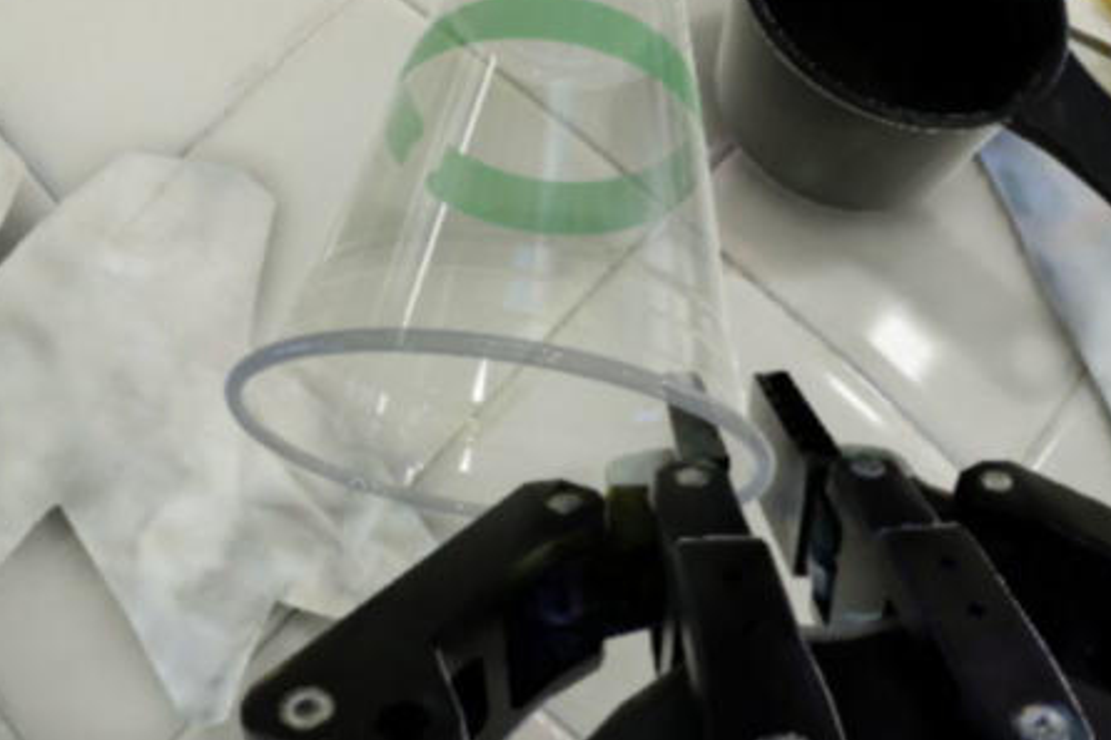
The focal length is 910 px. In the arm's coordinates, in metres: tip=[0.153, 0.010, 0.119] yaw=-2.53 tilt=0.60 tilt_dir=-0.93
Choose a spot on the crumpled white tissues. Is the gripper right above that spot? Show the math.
Crumpled white tissues: at (165, 517)
Where the gripper would land: (694, 447)
Gap right in the image ≈ -0.127 m
Gap up in the image ≈ -0.015 m
Image right, in the arm's axes = (cos(yaw), sin(yaw)) = (cos(-2.53), sin(-2.53)) = (-0.819, -0.574)
Image up, in the arm's axes = (-sin(yaw), cos(yaw)) = (0.574, -0.819)
Move = gap right × image right + gap up × image up = -0.127 × (-0.819, -0.574) + (-0.015) × (0.574, -0.819) = (0.095, 0.085) m
Target = tip + move = (0.153, 0.010) + (0.095, 0.085) = (0.248, 0.095) m
Length of the move = √(0.095² + 0.085²) = 0.127 m
Lined up (within 0.02 m)? 0.127 ≥ 0.02, so no
